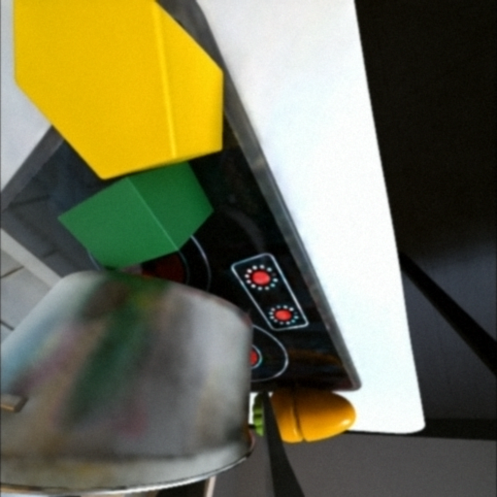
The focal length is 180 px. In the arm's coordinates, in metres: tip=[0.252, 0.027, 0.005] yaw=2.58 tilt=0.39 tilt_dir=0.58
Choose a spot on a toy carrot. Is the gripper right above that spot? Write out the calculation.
Toy carrot: at (315, 410)
Where the gripper would land: (245, 352)
Gap right in the image ≈ 0.061 m
Gap up in the image ≈ -0.078 m
Image right, in the arm's axes = (cos(yaw), sin(yaw)) = (cos(2.58), sin(2.58)) = (-0.846, 0.533)
Image up, in the arm's axes = (-sin(yaw), cos(yaw)) = (-0.533, -0.846)
Move = gap right × image right + gap up × image up = 0.061 × (-0.846, 0.533) + (-0.078) × (-0.533, -0.846) = (-0.010, 0.099) m
New position = tip + move = (0.252, 0.027) + (-0.010, 0.099) = (0.242, 0.126) m
Length of the move = √((-0.010)² + 0.099²) = 0.100 m
Lined up (within 0.02 m)? 0.100 ≥ 0.02, so no
